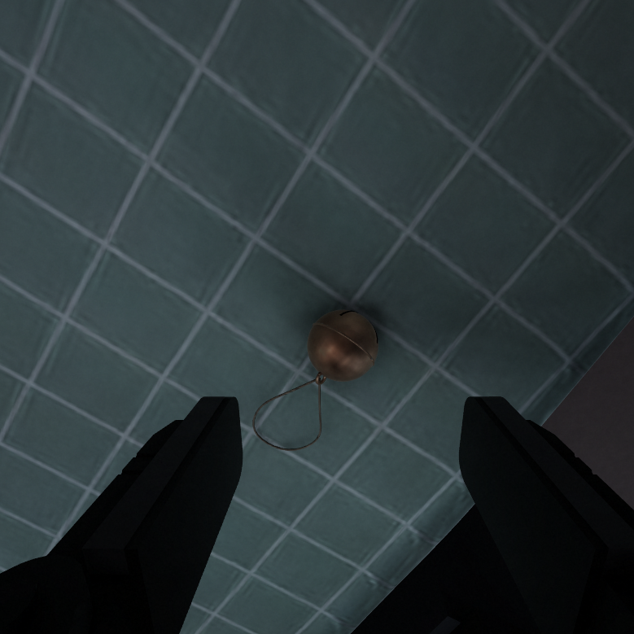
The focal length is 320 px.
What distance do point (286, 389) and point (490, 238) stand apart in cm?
10.6

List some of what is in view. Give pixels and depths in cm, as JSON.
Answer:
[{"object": "small brown ornament", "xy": [338, 339], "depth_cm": 11.0}]

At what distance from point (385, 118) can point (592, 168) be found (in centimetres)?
8.0

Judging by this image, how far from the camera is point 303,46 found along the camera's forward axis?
106 mm

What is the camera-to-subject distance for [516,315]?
0.422ft

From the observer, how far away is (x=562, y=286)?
124 mm

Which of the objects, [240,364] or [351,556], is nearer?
[240,364]

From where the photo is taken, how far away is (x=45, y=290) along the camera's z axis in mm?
138

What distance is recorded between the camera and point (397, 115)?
0.361 feet

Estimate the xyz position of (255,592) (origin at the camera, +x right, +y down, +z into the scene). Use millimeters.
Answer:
(-32, 150, 183)

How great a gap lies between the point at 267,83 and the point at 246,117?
0.53 inches

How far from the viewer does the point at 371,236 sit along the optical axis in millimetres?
123

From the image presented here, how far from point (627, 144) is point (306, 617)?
0.27 metres

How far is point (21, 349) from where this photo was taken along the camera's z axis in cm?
14.7

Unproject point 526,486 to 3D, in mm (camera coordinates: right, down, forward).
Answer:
(34, 27, 50)

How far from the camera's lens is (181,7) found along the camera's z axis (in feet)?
0.35

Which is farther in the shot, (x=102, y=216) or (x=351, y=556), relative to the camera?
(x=351, y=556)
